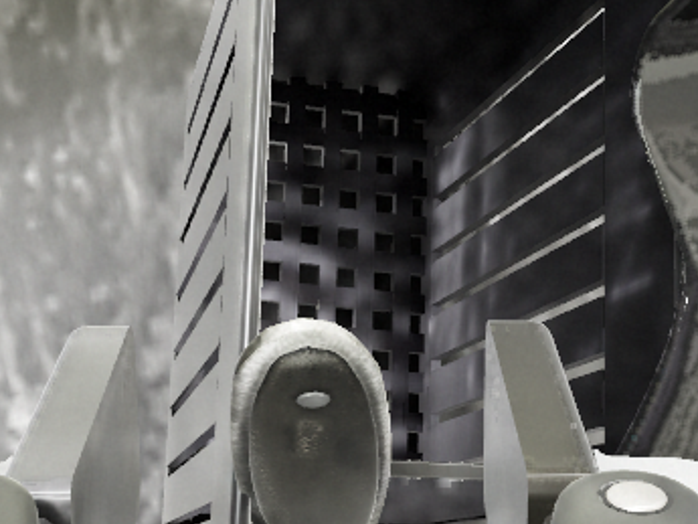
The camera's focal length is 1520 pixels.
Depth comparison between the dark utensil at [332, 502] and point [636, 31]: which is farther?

Point [636, 31]

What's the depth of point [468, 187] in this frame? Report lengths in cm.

28.5 cm

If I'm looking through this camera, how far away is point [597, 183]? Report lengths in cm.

22.8 cm

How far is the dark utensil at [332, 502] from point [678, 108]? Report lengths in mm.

63 mm

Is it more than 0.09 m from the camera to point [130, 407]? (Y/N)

Y

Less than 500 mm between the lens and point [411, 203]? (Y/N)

Y

